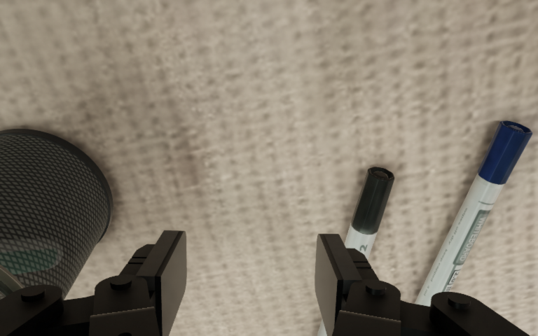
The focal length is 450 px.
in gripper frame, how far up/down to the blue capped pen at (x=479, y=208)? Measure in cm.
1.1 cm down
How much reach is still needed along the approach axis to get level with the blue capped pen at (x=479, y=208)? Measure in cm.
9.3 cm
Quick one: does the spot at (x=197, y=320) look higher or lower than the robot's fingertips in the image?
Lower
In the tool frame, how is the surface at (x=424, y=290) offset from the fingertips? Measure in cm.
10.5 cm right, 7.1 cm down, 11.6 cm forward
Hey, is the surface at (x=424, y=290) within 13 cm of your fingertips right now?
No
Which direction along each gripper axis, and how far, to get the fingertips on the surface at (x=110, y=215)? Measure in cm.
8.3 cm left, 1.9 cm down, 10.9 cm forward
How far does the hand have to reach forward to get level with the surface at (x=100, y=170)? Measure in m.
0.106 m
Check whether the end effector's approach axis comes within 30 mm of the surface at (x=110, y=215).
No
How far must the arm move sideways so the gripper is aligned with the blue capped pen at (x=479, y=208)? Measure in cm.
12.2 cm right
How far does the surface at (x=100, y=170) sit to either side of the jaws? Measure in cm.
8.5 cm left
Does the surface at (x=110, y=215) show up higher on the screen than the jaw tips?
Yes
